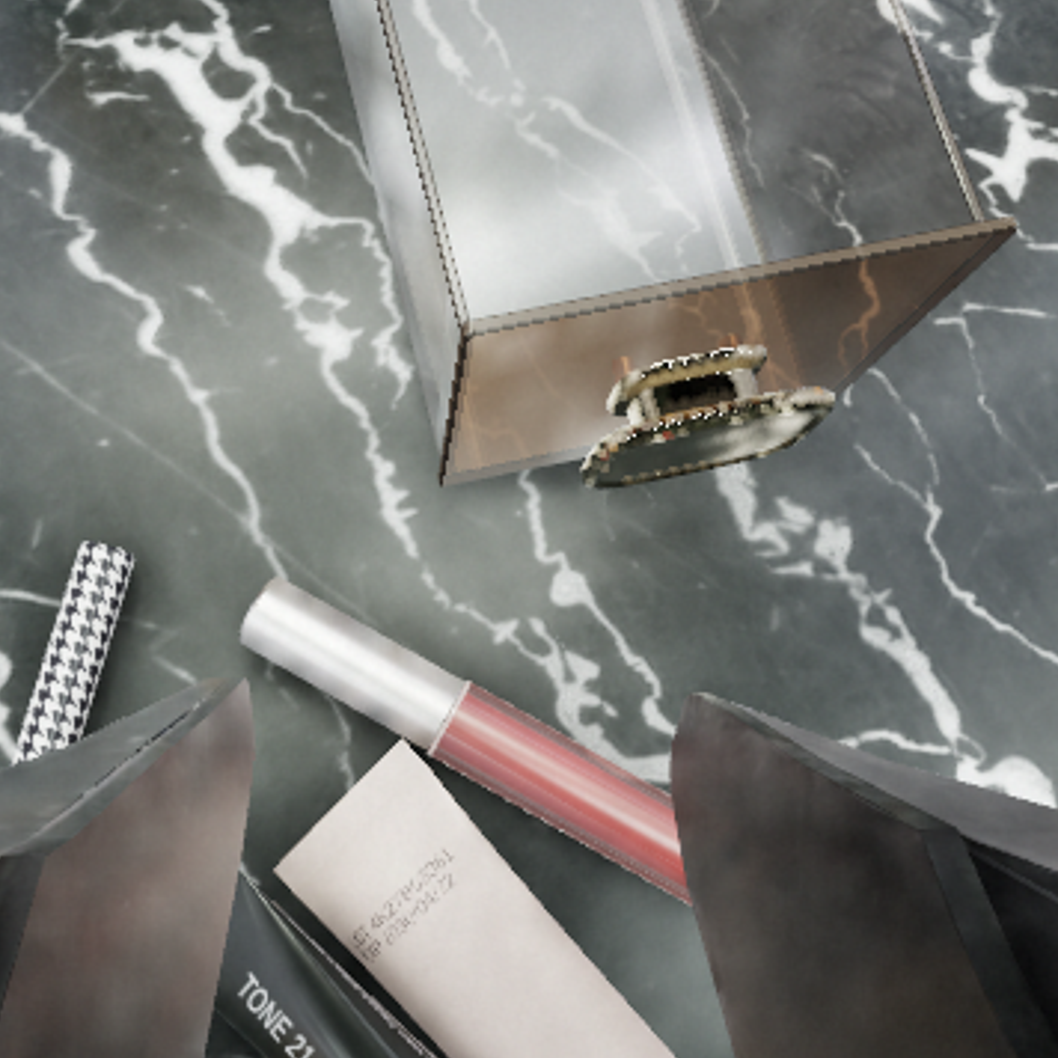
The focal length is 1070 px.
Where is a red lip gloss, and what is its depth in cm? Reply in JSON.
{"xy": [545, 774], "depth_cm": 18.2}
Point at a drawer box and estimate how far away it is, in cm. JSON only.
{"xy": [578, 105], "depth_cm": 22.5}
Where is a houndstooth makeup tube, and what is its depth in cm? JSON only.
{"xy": [84, 640], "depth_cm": 19.1}
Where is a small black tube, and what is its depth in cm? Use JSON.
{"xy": [367, 1053], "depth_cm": 16.9}
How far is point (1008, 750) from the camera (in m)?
0.20
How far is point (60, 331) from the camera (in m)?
0.22
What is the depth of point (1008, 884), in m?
0.07
